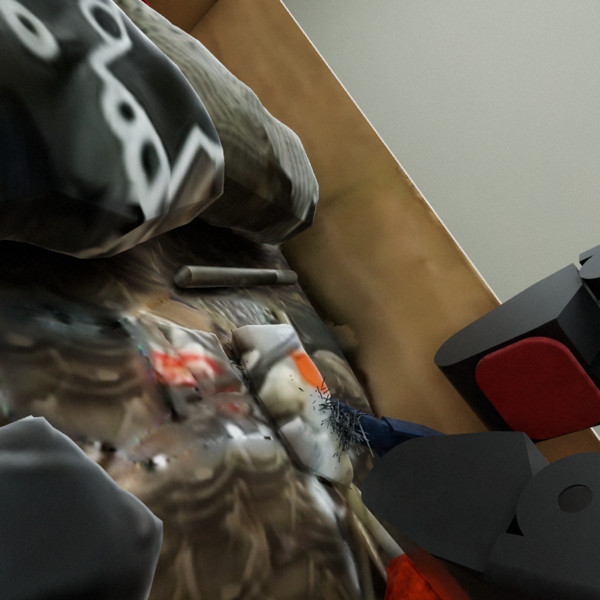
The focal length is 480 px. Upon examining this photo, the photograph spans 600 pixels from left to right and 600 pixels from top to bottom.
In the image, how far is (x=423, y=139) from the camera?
1.907 meters

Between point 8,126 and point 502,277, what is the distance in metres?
1.856

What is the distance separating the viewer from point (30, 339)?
0.325 ft

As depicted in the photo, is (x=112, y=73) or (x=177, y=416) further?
(x=177, y=416)

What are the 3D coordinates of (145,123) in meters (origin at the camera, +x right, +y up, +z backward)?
(-0.029, 0.033, -0.089)

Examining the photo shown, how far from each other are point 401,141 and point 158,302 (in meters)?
1.972

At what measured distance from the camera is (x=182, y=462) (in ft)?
0.361

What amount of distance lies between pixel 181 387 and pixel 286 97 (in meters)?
0.210

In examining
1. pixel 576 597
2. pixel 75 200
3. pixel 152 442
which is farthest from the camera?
pixel 152 442

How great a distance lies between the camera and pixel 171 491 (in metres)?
0.104

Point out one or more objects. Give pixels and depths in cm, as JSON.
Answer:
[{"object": "small white bottle", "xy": [294, 419], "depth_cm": 14.1}, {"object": "blue brush", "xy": [380, 434], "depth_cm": 15.5}, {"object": "long metal rod", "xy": [200, 272], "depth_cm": 16.8}, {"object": "crumpled wrapper", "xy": [198, 357], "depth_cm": 13.2}]

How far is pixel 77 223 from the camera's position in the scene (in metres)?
0.095

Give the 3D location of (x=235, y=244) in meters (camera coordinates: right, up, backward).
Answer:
(-0.032, 0.028, -0.237)

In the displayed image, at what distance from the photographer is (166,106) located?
0.319 feet

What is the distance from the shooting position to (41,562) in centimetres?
3.9

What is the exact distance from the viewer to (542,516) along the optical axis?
0.267 feet

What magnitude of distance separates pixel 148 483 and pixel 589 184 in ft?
6.232

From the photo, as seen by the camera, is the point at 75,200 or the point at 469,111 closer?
the point at 75,200
